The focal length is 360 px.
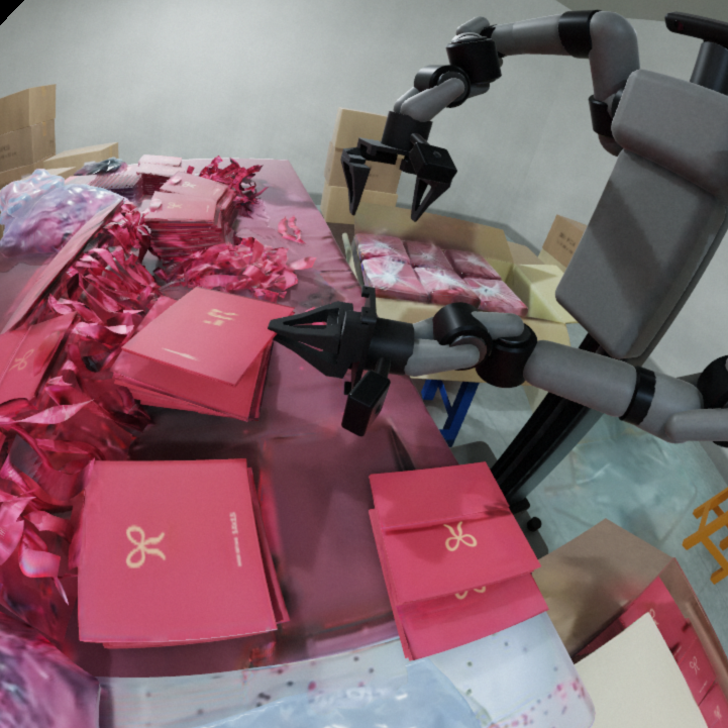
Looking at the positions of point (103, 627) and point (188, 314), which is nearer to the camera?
point (103, 627)

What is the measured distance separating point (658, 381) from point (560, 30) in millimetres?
529

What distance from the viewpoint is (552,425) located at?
69.0 centimetres

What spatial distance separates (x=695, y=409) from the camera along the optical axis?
10.09 inches

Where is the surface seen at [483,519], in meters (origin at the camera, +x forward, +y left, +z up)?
(0.318, -0.116, -0.153)

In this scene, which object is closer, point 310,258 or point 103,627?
point 103,627

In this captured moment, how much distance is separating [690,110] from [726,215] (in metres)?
0.227

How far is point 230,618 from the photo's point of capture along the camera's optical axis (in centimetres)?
18.9

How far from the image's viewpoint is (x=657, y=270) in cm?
34.3

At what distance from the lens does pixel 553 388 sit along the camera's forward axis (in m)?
0.344

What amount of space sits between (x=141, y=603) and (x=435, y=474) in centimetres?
30.1

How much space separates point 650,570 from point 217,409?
0.699 metres

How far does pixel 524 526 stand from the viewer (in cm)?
92.1

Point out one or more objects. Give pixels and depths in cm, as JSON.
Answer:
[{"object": "red paper gift bag", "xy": [203, 322], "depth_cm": 35.1}]

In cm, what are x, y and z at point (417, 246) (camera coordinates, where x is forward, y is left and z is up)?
(107.3, -16.3, 36.5)

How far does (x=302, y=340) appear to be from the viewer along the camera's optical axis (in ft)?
1.139

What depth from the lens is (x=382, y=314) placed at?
81.1cm

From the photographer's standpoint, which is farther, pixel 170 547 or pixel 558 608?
pixel 558 608
